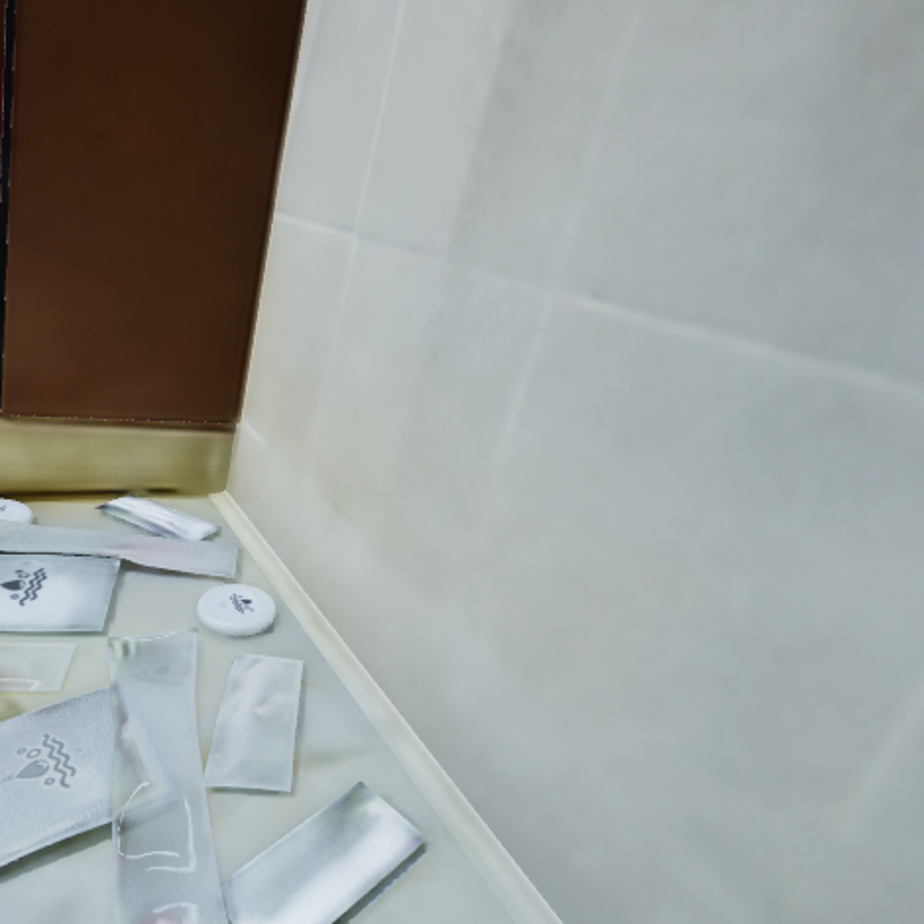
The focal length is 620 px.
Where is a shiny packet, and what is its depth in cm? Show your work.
Pixel: (276, 885)
Edges: (292, 831), (349, 907)
Size in the image = sqrt((349 - 292)^2 + (907 - 831)^2) = 95 px
Actual size ≈ 3.6 cm
Depth = focal length * actual size / size in the image = 620 * 3.6 / 95 = 23.5 cm
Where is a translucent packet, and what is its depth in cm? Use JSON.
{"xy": [144, 854], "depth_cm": 21.2}
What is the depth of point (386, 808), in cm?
25.8
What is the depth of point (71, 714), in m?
0.26
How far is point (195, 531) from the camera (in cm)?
42.2
